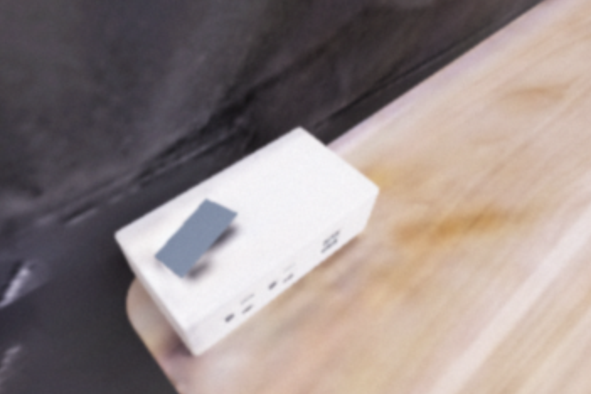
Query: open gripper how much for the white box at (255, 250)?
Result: I'd say 8.0 centimetres.
